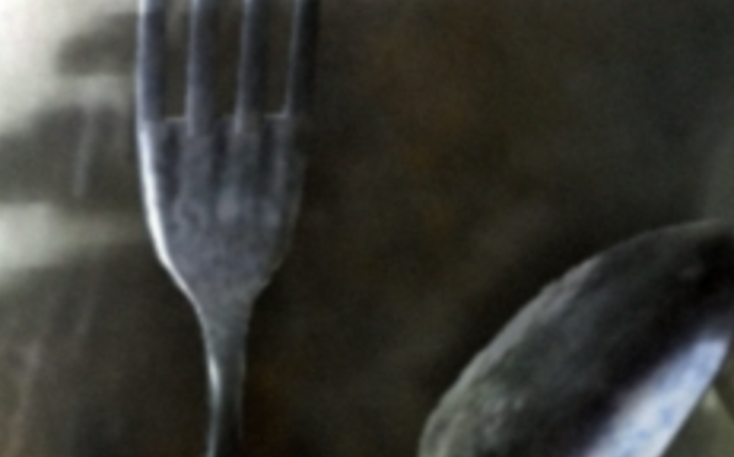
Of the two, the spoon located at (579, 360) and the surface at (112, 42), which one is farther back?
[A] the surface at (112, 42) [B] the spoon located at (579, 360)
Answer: B
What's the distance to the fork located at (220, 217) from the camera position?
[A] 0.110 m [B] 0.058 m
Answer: A
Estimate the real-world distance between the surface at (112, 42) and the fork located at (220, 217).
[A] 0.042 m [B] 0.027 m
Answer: B
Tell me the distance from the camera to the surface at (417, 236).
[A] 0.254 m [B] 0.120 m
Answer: B
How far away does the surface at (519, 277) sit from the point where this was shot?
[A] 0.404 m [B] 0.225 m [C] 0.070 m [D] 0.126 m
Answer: D
